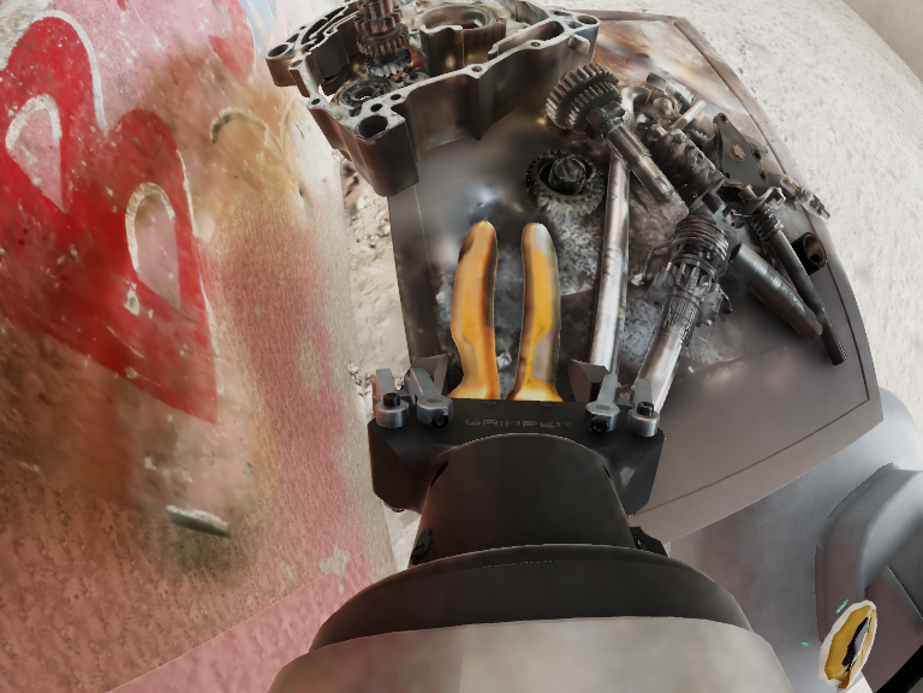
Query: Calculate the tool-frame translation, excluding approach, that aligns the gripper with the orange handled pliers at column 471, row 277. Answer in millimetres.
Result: The in-plane displacement from the gripper axis to the orange handled pliers at column 471, row 277 amounts to 22 mm to the left and 46 mm up.
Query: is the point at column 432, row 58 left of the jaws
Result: Yes
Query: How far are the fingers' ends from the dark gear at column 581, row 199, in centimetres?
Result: Roughly 12.1 cm.
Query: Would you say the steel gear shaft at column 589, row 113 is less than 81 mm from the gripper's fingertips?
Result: No
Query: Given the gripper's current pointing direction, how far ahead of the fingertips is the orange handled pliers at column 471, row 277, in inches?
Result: The orange handled pliers at column 471, row 277 is 0.4 in ahead.
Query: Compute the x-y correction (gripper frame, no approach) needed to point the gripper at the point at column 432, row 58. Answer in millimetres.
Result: To center the point at column 432, row 58 on the tool axis, the gripper moves 57 mm to the left and 219 mm up.
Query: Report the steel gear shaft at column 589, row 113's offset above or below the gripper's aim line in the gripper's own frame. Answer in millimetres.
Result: The gripper's vertical error to the steel gear shaft at column 589, row 113, expressed in its own frame, is 162 mm up.
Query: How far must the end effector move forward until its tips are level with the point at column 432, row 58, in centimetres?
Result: Roughly 8.4 cm.
